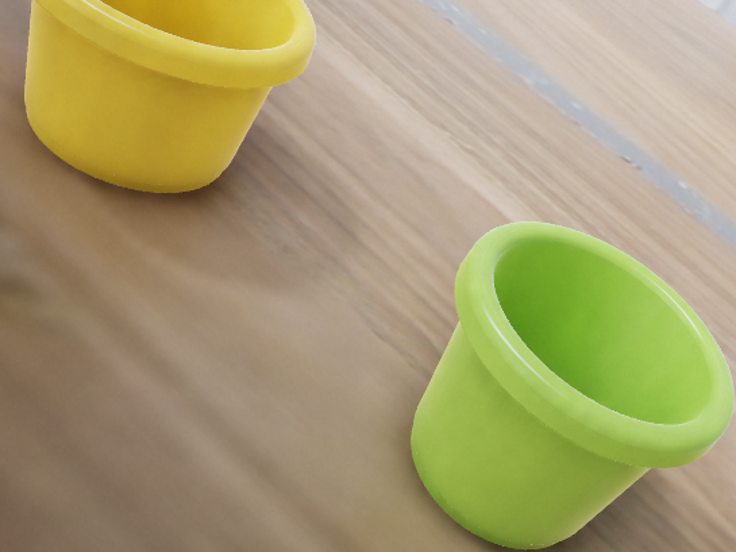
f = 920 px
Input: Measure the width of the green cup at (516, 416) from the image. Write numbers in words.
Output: Fifty-three millimetres.
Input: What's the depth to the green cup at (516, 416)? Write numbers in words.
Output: One hundred thirty-three millimetres.
